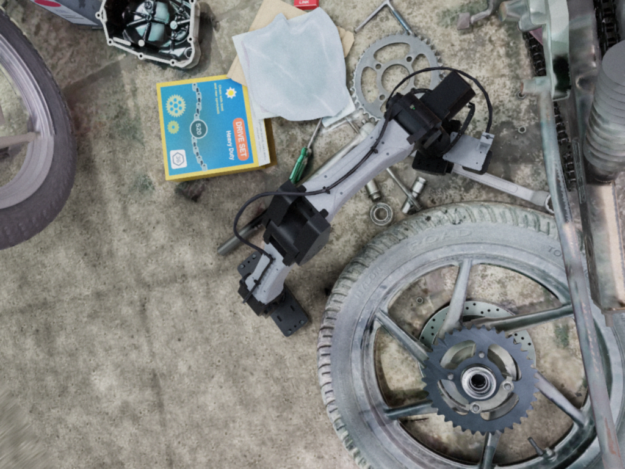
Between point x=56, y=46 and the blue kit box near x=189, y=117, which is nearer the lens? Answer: blue kit box near x=189, y=117
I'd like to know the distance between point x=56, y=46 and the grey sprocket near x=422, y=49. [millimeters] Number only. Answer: 957
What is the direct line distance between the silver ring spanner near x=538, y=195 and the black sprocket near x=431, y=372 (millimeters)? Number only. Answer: 394
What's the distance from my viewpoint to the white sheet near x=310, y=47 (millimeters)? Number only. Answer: 1015
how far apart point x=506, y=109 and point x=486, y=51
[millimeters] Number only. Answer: 124
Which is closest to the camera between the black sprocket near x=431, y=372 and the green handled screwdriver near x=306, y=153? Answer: black sprocket
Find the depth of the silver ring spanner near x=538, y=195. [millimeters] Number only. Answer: 909
